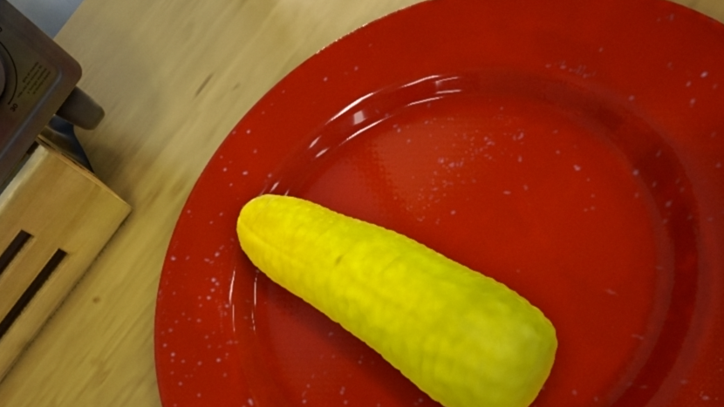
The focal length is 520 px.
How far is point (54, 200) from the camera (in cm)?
29.4
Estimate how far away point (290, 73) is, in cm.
27.5
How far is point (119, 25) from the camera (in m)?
0.438
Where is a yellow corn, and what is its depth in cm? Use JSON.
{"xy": [454, 311], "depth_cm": 16.2}
